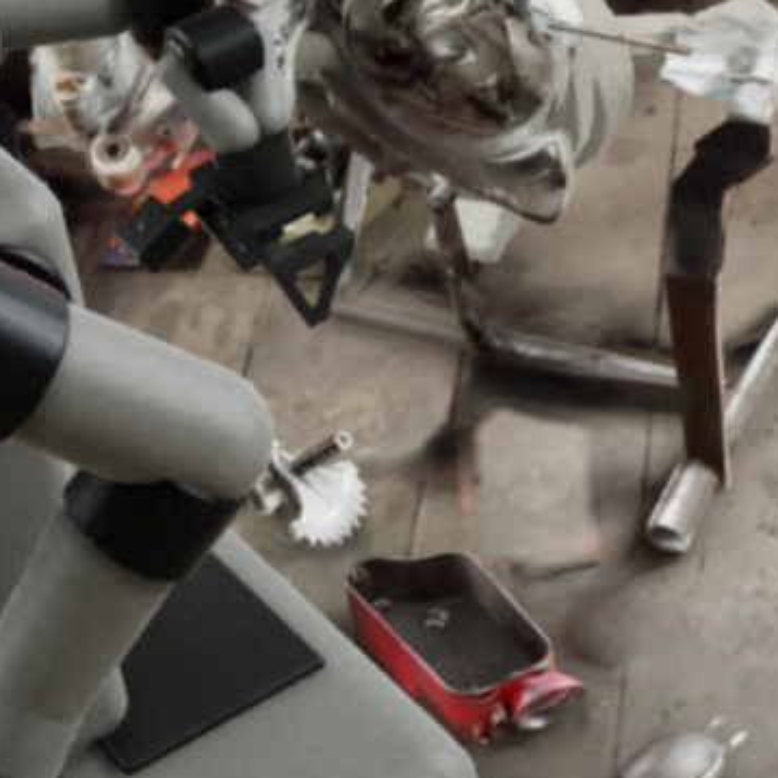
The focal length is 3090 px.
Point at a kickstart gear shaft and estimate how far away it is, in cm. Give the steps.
Position in the image: (330, 519)
Edges: (301, 453), (313, 545)
Span in the image = √((313 − 301)² + (545 − 453)²) = 93 px
True span ≈ 7.2 cm
Depth = focal length × true span ÷ span in the image = 3090 × 7.2 ÷ 93 = 239.2 cm
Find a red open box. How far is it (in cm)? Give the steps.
Position in the image: (482, 688)
Edges: (405, 688), (509, 595)
Span in the image = √((509 − 405)² + (688 − 595)²) = 140 px
True span ≈ 10.1 cm
Depth = focal length × true span ÷ span in the image = 3090 × 10.1 ÷ 140 = 222.9 cm
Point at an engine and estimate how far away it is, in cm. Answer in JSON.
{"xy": [477, 18], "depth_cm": 229.6}
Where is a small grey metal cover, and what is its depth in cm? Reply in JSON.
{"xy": [694, 753], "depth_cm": 216.8}
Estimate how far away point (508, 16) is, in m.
2.296
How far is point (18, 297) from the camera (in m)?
1.663
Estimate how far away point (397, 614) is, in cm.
234.6
